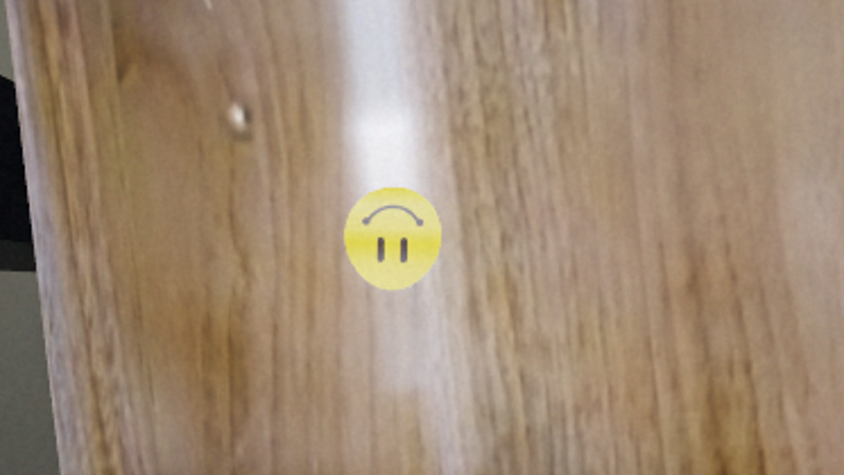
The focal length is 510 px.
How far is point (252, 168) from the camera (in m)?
0.138
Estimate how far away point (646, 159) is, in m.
0.128
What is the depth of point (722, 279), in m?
0.127
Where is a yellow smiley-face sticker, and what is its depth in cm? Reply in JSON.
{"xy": [406, 247], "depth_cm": 13.3}
